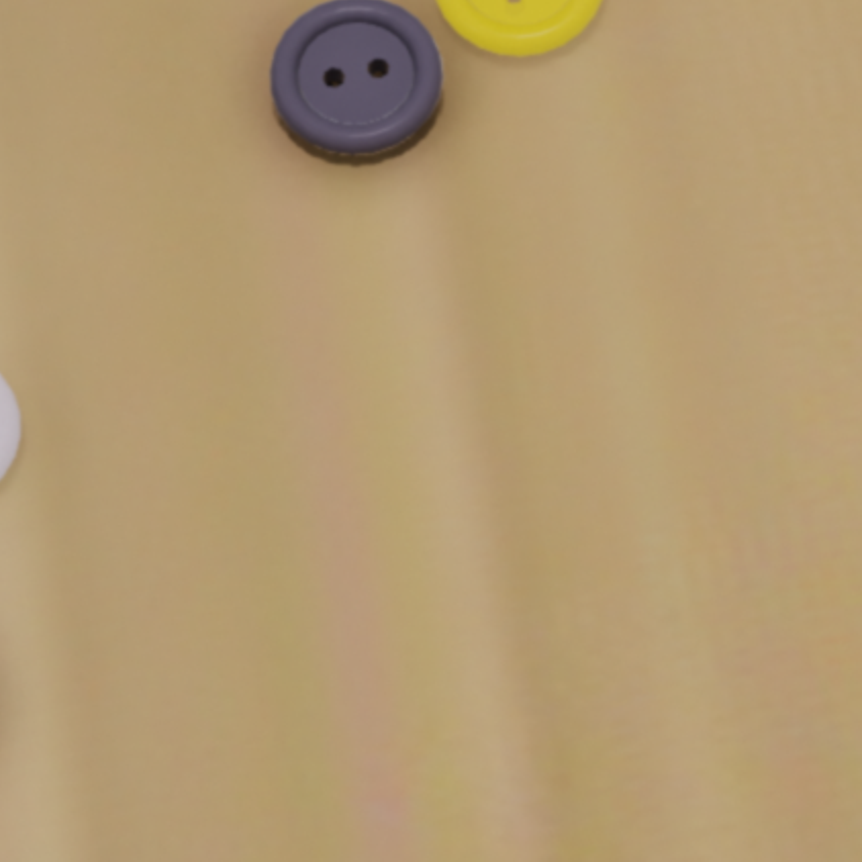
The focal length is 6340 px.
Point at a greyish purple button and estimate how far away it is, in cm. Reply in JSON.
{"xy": [311, 62], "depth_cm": 42.0}
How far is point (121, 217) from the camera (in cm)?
41.7
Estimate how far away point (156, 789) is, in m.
0.40
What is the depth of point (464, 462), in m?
0.41
